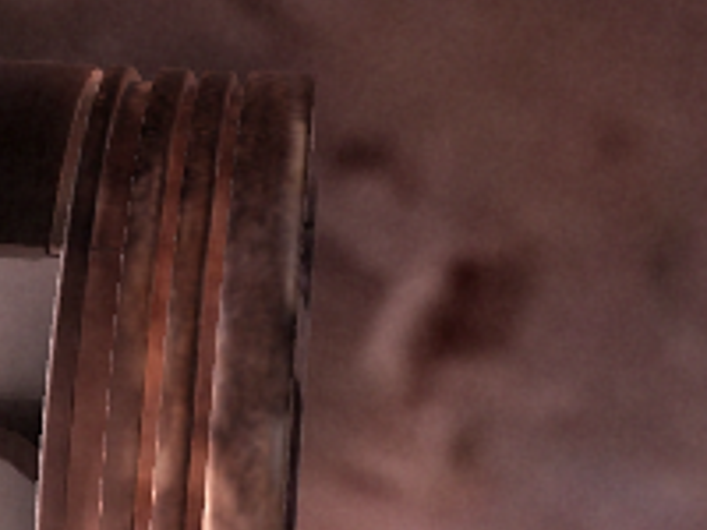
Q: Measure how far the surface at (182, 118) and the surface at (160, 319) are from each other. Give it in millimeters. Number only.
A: 22
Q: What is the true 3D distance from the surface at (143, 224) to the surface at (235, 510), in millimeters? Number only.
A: 23
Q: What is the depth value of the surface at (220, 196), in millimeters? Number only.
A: 167
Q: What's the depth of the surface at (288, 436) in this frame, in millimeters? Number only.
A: 157
